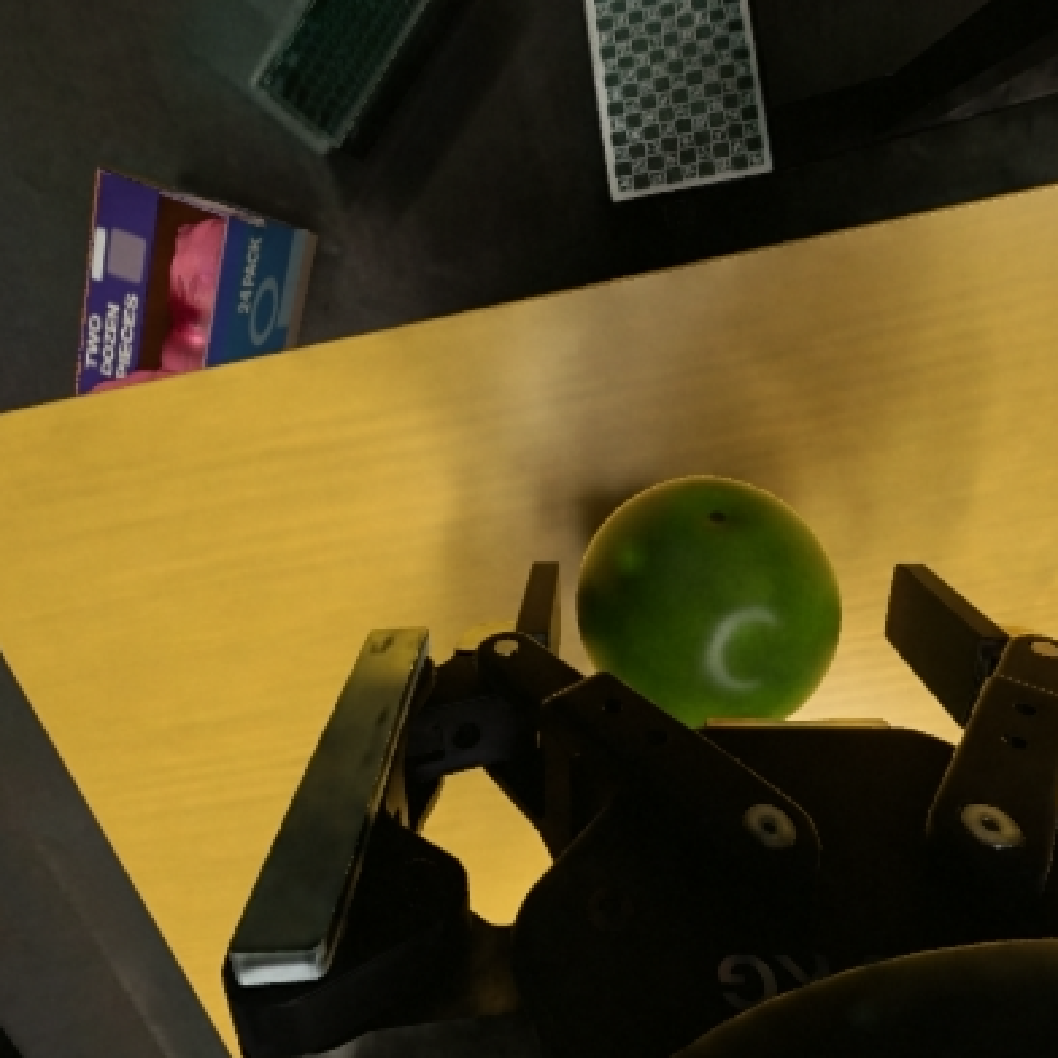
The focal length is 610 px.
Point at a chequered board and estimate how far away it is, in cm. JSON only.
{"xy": [700, 133], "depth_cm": 72.0}
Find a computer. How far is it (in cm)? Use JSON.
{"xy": [363, 44], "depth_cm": 71.6}
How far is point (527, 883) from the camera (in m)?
0.235
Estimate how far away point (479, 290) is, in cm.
88.3
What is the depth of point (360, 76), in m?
0.726
